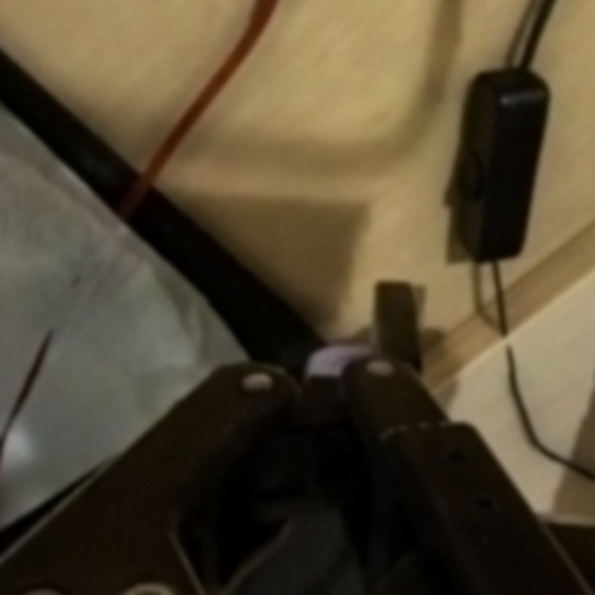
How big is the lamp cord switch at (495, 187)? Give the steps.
Physical size ≈ 5.8 cm
Edges: (483, 264), (515, 67)
Apparent size = √((515 − 483)² + (264 − 67)²) = 200 px
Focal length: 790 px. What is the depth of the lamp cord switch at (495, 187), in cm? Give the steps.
Distance = focal length × physical size / apparent size = 790 × 5.8 / 200 = 22.9 cm
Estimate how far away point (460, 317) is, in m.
0.281
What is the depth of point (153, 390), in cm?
24.0
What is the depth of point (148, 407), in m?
0.242
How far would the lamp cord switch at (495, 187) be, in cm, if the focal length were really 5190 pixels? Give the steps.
Distance = focal length × physical size / apparent size = 5190 × 5.8 / 200 = 150.5 cm
